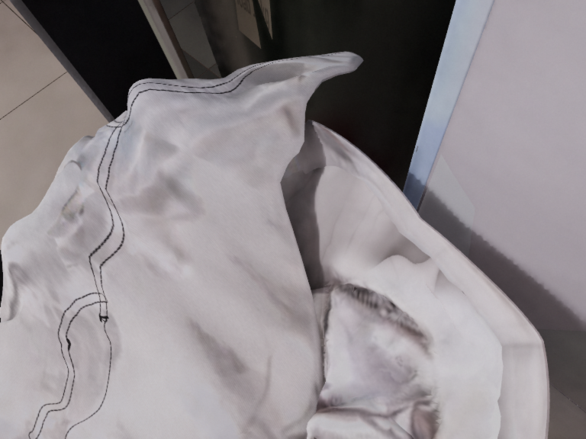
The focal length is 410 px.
What's the camera depth reading for pixel (497,394) (inches)? -> 8 inches
how far is it pixel (201,3) to pixel (463,56)
(Unit: inches) -> 30 inches
How far is pixel (450,5) from me, looking through this camera (inches)? -> 16 inches
